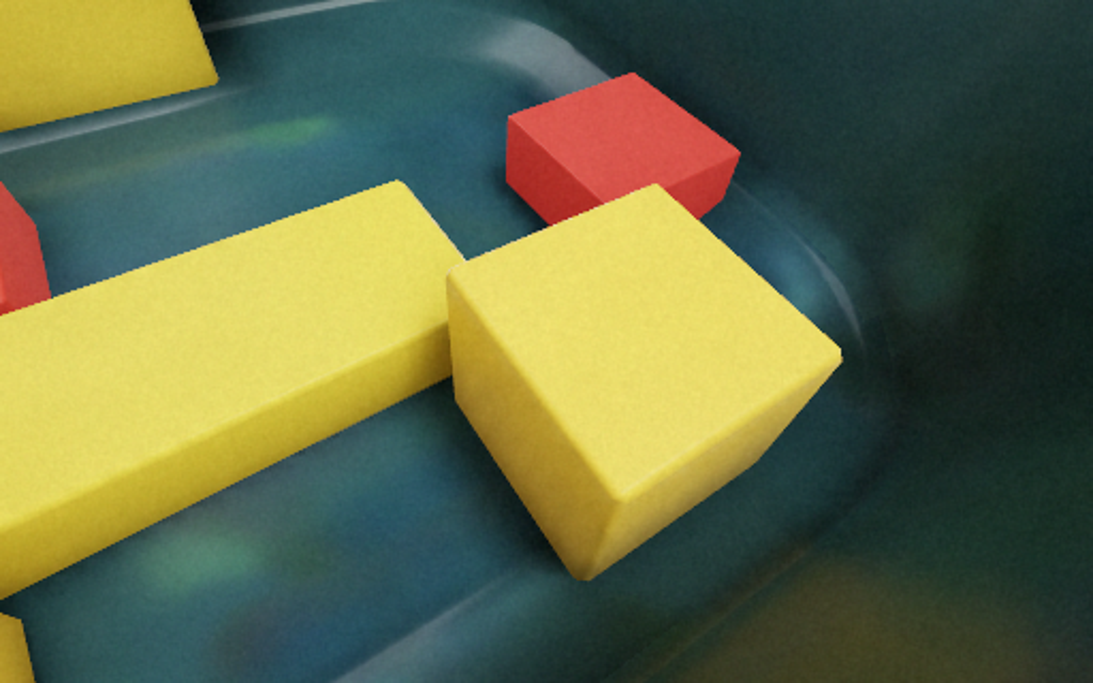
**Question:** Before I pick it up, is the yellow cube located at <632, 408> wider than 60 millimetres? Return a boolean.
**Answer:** False

